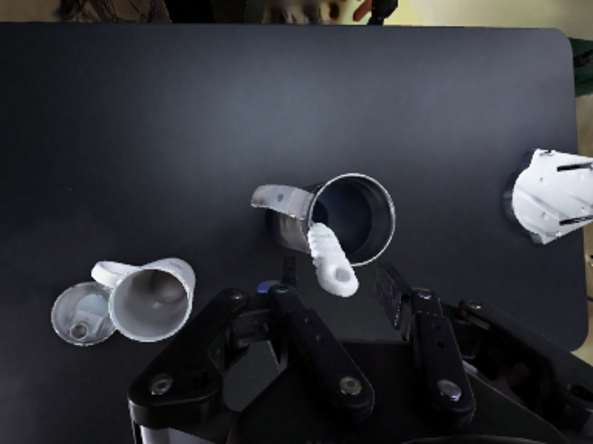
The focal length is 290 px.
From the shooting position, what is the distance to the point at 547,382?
0.281 feet

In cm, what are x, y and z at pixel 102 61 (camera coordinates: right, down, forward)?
(-27.6, -22.7, 41.1)

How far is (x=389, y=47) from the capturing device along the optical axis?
52.3cm

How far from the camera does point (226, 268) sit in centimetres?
45.7

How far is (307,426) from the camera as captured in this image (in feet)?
0.221

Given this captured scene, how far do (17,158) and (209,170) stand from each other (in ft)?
0.822

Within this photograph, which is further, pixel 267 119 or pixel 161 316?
pixel 267 119

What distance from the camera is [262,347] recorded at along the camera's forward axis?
18.61 inches

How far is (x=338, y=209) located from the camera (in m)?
0.407

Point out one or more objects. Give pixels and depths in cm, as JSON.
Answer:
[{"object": "flat white plate", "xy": [542, 201], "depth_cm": 58.8}, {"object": "white brush", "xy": [322, 243], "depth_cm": 19.4}, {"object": "white mug", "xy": [155, 297], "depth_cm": 42.2}]

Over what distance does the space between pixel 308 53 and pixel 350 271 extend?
44.7cm

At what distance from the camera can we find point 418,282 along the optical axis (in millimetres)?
545

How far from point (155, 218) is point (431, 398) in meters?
0.437

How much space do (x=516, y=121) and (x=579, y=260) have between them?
13.46 inches

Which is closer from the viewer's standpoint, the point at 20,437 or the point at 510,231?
the point at 20,437

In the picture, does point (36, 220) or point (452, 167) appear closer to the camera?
point (36, 220)

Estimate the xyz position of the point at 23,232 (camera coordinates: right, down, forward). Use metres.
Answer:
(-0.374, 0.016, 0.388)

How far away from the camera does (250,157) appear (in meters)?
0.464
